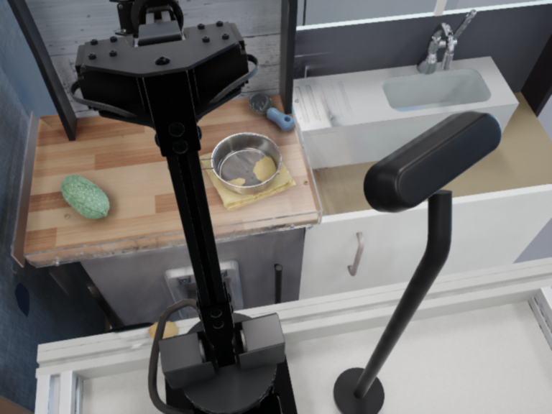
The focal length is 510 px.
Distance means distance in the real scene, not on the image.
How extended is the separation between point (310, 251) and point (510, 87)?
47.6 cm

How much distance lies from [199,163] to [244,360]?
8.26 inches

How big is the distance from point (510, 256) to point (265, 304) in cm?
49.6

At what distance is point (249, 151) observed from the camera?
747 millimetres

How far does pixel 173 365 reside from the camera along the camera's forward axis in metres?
0.433

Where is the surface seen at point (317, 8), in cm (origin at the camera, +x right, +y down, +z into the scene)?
(10.9, -52.4, 134.3)

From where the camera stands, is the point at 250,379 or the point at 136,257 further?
the point at 136,257

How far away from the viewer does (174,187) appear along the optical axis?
0.327m

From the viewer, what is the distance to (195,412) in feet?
1.609

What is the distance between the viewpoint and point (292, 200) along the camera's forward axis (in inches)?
27.76

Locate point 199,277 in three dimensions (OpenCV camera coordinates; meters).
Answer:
(-0.057, 0.053, 0.380)

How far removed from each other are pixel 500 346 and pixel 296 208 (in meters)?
0.316

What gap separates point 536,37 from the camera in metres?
0.830

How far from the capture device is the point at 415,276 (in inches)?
13.31

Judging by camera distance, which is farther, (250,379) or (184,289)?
(184,289)

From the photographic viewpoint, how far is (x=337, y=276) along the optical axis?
0.947 m

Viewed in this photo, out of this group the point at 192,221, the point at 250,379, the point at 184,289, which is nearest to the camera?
the point at 192,221
